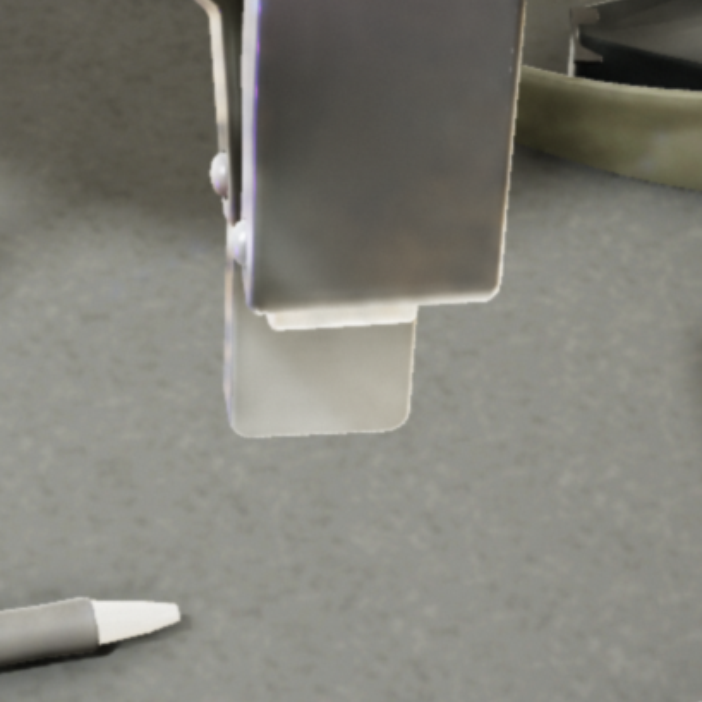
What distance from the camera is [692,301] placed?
2.772 ft

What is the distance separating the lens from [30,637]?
2.463 ft

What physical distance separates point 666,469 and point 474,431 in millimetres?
43

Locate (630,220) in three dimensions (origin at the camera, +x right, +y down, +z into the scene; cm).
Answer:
(6.5, -3.1, 86.3)

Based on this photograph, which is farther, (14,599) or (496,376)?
(496,376)

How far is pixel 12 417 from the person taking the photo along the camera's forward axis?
0.81m

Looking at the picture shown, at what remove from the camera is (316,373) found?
1.431 ft

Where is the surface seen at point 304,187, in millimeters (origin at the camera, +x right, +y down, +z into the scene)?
(-5, -17, 380)

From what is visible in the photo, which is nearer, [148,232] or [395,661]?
[395,661]

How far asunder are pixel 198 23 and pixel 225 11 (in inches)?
19.85

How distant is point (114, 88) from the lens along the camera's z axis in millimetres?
887

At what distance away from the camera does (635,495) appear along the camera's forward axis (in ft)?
2.63

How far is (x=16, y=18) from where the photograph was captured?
0.90m

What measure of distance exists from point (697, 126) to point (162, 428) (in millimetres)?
148

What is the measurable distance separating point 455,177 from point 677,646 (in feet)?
1.31

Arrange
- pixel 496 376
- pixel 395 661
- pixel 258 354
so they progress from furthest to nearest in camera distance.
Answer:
1. pixel 496 376
2. pixel 395 661
3. pixel 258 354

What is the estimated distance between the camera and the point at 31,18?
905 mm

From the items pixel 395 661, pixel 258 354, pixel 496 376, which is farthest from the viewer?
pixel 496 376

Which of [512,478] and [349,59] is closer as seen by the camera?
[349,59]

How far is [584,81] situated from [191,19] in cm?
10.7

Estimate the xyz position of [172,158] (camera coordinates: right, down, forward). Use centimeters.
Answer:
(-4.2, -4.5, 87.1)

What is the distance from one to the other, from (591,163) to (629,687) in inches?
6.29

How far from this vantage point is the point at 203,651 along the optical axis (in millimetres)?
763
